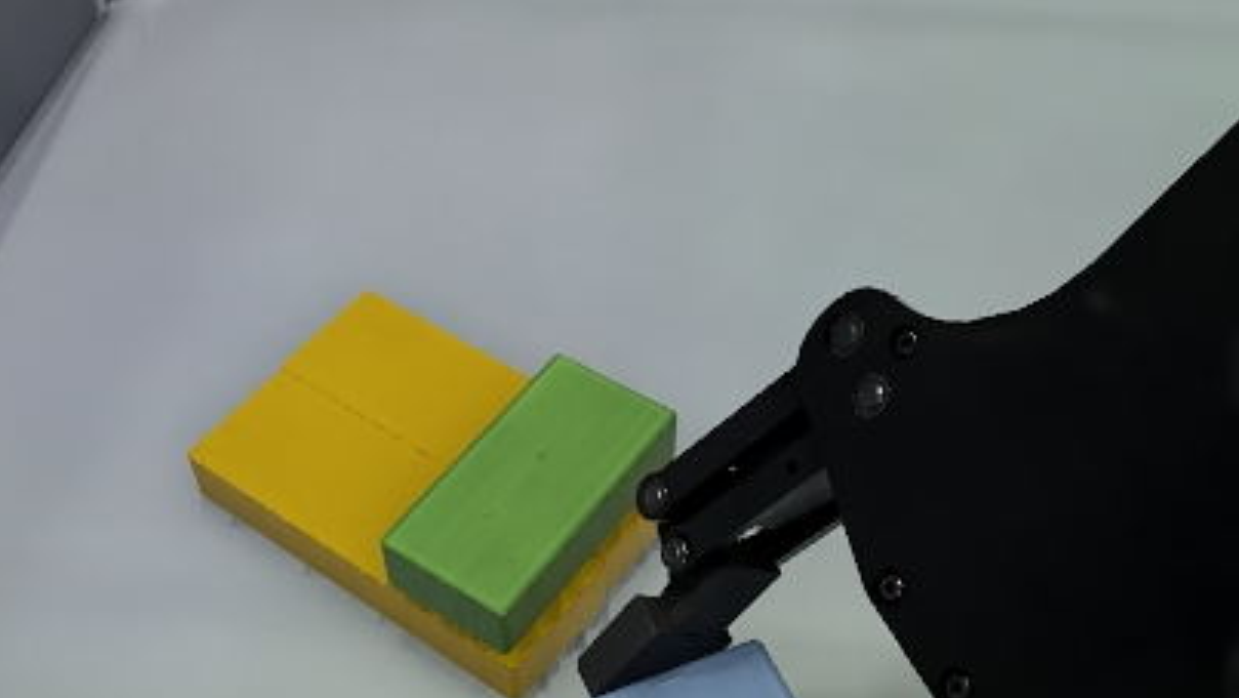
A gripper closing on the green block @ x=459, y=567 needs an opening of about 3.3 cm.
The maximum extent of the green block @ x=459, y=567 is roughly 6.2 cm.
